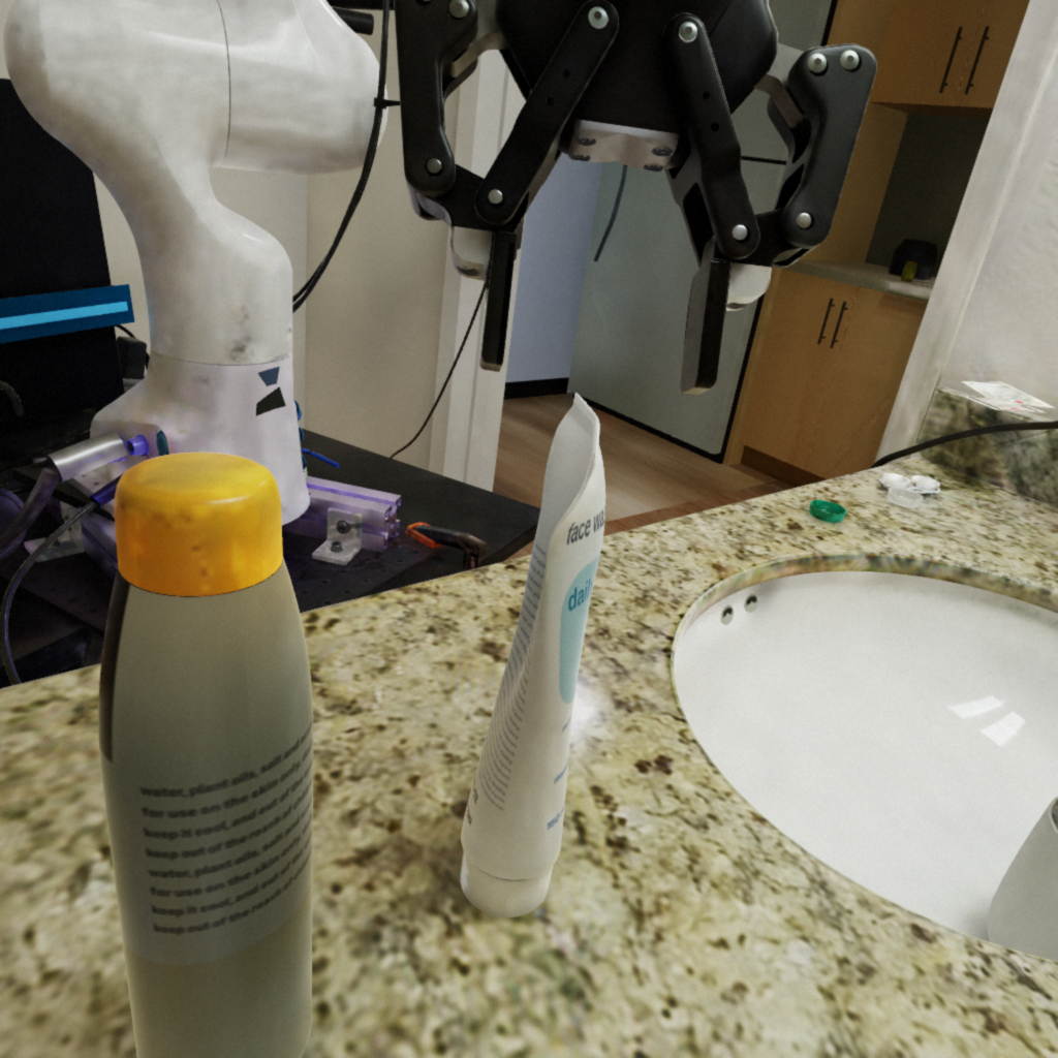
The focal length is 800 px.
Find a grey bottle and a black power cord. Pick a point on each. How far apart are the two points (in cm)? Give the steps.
Grey bottle: at (194, 958), depth ≈ 19.9 cm
Black power cord: at (1031, 426), depth ≈ 77.4 cm
Difference in the image plane ≈ 60.3 cm
Depth difference = 77.4 − 19.9 = 57.5 cm
Total distance = √(difference in the image plane² + depth difference²) = √(60.3² + 57.5²) = 83.3 cm
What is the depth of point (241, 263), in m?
0.60
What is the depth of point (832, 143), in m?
0.23
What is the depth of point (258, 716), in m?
0.18
